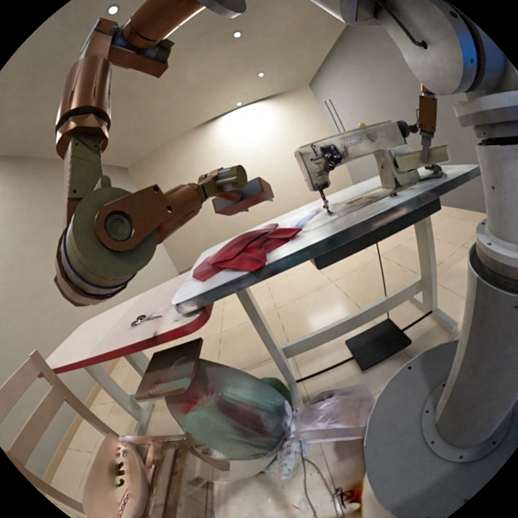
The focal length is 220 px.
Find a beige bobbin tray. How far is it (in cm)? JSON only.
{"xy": [413, 161], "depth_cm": 42.9}
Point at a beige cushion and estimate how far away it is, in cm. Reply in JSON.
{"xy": [119, 460], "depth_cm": 38.6}
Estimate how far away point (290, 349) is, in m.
0.990
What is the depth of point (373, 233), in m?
0.573
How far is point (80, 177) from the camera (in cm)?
13.6
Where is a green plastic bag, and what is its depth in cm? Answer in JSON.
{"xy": [228, 426], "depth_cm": 57.4}
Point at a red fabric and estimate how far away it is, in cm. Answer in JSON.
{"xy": [253, 248], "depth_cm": 56.5}
